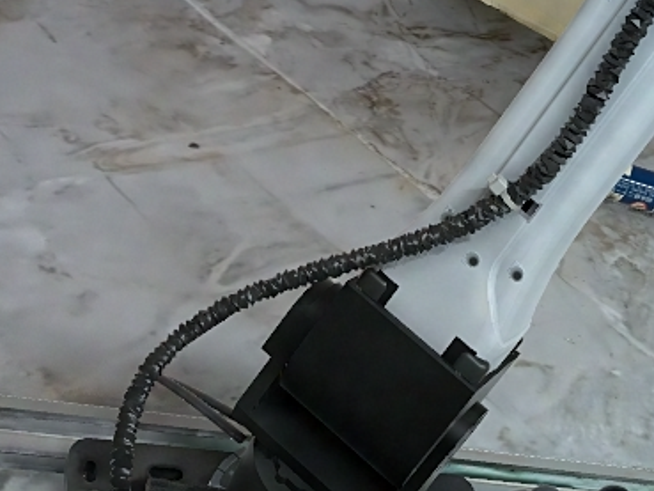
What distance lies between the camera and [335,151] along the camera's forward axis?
2.774 ft

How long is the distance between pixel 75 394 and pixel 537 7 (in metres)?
0.474

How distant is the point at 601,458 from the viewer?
0.765 meters

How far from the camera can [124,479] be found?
1.795ft

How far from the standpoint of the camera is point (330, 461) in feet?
1.965

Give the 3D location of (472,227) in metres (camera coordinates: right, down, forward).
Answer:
(0.054, -0.007, 0.532)

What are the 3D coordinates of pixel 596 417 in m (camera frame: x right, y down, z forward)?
(0.147, 0.094, 0.781)

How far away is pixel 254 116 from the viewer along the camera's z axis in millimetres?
842

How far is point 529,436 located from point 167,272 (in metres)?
0.209

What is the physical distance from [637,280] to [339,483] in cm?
33.0

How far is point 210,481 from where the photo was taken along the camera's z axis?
65.9 cm

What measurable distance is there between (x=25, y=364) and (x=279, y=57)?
11.24 inches

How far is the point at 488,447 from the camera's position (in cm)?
74.4

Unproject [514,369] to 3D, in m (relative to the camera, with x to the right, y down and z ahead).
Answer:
(0.103, 0.068, 0.784)

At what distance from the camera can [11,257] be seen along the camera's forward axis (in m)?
0.722

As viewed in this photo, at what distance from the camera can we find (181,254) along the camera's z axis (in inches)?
29.87
